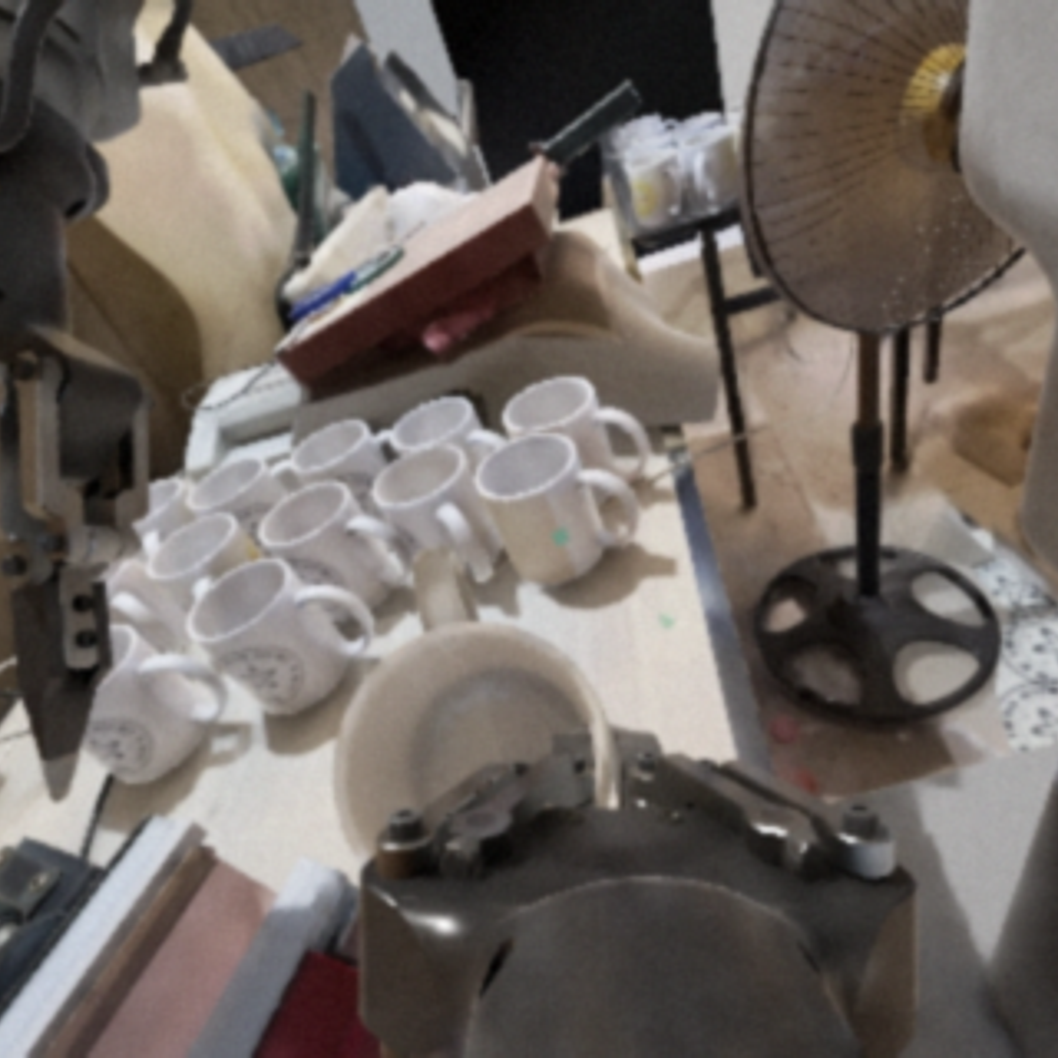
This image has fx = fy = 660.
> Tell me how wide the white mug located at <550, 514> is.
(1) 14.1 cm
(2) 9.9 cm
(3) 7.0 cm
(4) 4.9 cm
(2) 9.9 cm
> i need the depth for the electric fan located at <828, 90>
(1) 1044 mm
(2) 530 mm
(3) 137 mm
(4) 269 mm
(2) 530 mm
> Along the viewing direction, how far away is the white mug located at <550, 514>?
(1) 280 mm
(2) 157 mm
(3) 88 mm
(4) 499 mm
(4) 499 mm
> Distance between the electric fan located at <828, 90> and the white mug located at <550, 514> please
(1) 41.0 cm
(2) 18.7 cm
(1) 41.0 cm
